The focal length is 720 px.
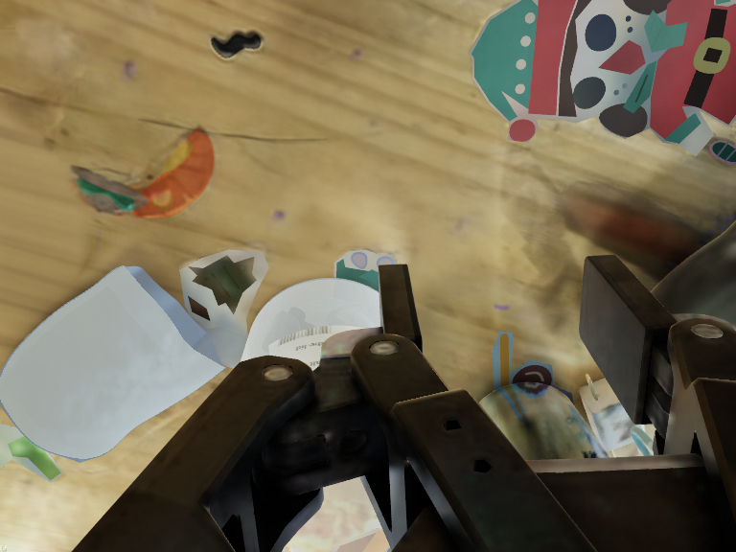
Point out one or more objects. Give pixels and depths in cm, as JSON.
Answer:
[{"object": "pale curved rectangular sheet", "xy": [74, 372], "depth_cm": 35.7}]

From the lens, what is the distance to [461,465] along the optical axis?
87 mm

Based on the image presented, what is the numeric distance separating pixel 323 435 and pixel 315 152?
0.232m

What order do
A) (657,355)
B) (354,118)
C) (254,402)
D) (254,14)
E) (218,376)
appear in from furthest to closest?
(218,376)
(354,118)
(254,14)
(657,355)
(254,402)

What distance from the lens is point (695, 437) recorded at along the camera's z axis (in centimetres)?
10.2

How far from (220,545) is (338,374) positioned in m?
0.048

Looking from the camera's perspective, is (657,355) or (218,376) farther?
(218,376)

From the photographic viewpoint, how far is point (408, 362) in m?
0.118

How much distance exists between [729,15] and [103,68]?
279mm

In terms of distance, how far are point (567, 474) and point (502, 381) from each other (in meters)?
0.313

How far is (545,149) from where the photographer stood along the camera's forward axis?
344 mm

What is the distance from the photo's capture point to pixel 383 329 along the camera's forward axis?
137 mm

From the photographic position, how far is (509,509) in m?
0.080

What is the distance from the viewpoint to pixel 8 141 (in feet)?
1.057

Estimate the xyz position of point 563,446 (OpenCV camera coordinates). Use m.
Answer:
(0.094, 0.082, 0.346)

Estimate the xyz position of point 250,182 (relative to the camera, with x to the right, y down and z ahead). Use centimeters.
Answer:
(-5.6, -4.4, 34.0)

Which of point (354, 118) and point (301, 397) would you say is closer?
point (301, 397)

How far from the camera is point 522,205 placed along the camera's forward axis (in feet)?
1.169
